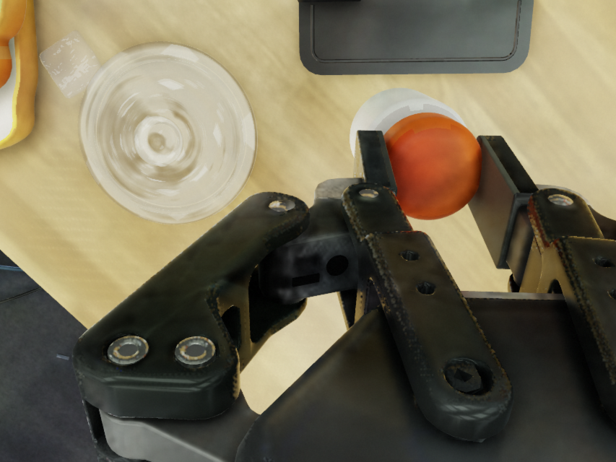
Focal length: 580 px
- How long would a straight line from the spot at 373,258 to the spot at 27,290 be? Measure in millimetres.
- 1201 millimetres.
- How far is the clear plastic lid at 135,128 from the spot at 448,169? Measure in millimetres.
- 204 millimetres.
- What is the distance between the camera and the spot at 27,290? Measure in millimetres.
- 1148 millimetres.
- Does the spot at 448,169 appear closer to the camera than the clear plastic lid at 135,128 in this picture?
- Yes.
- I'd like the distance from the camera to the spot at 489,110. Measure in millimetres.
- 308 millimetres.
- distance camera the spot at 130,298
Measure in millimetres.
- 94 millimetres.
